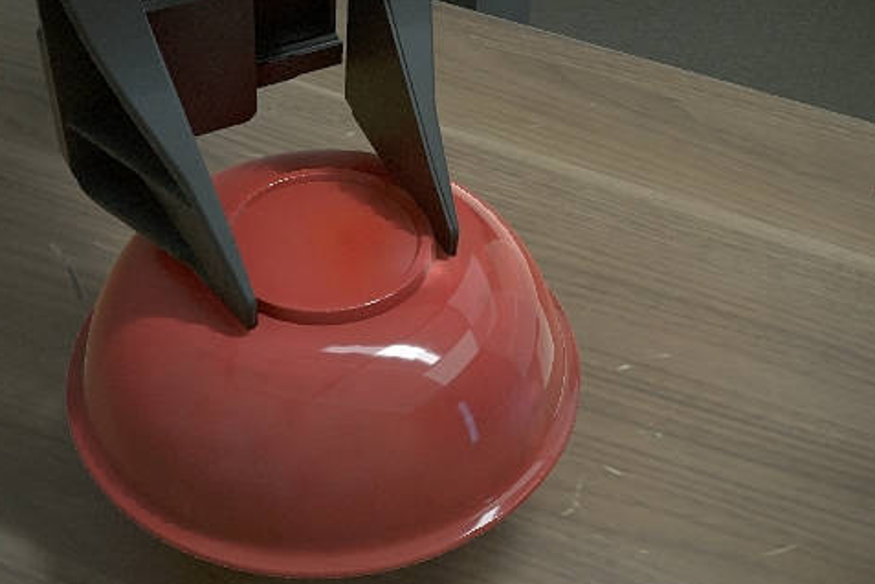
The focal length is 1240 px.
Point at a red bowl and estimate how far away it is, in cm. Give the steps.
Position in the image: (211, 417)
Edge pixels: (132, 521), (510, 227)
Apparent size = sqrt((510 - 132)**2 + (521 - 227)**2) = 479 px
True size ~ 14.1 cm
Distance from the camera = focal length * true size / apparent size = 1240 * 14.1 / 479 = 36.5 cm
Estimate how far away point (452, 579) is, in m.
0.405
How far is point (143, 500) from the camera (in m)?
0.352
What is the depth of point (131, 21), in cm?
31.5
